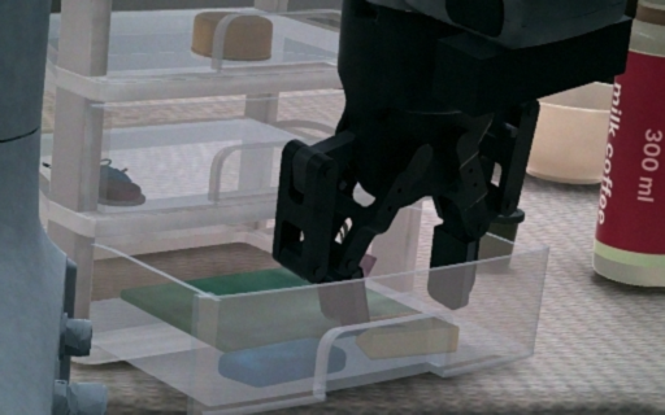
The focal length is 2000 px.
farther item, pixel (448, 254) vs pixel (581, 91) ... pixel (581, 91)
pixel (496, 222)/pixel (85, 221) farther from lens ... pixel (496, 222)
direct distance pixel (496, 222)–pixel (85, 221) ... 30 centimetres
